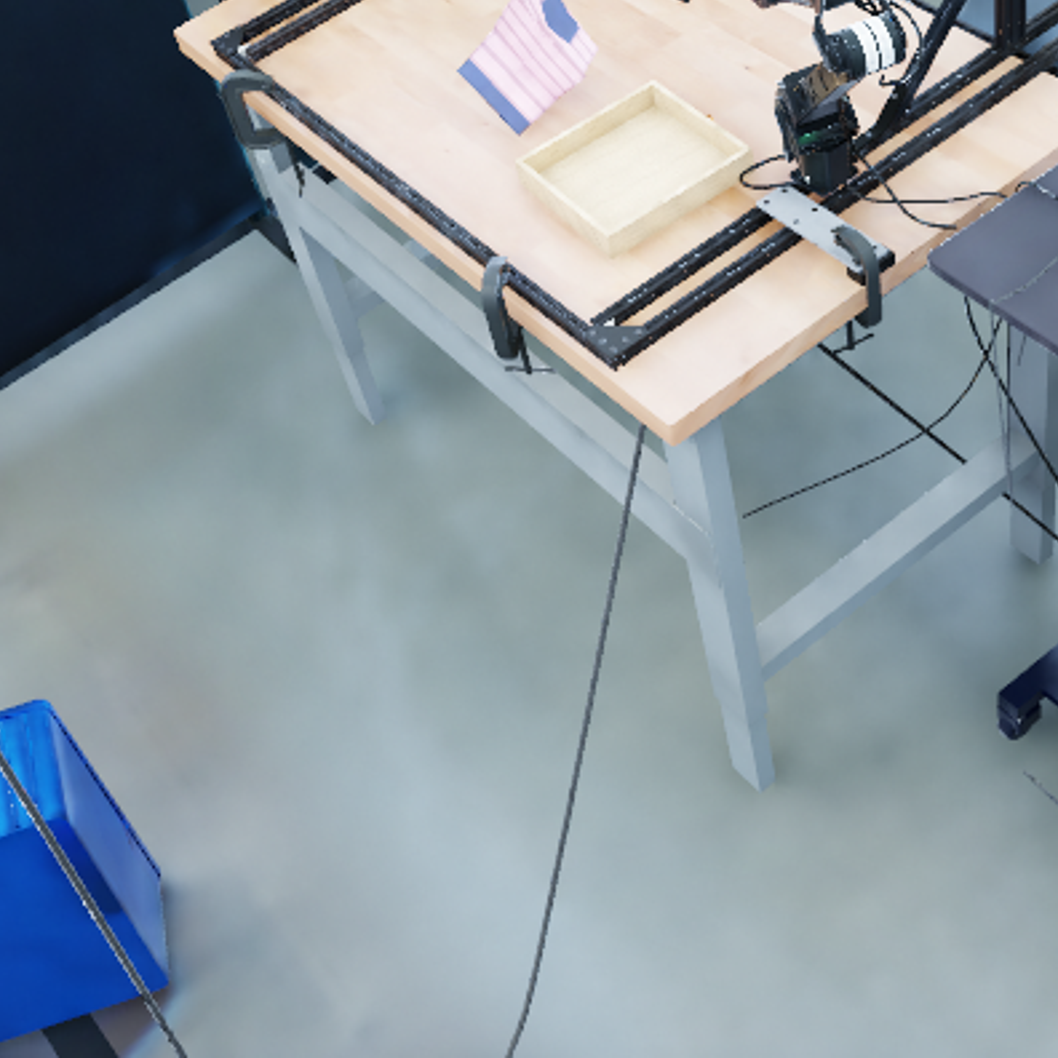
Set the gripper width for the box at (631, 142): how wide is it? 0.24 m
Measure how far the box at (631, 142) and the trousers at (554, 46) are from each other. 0.17 m
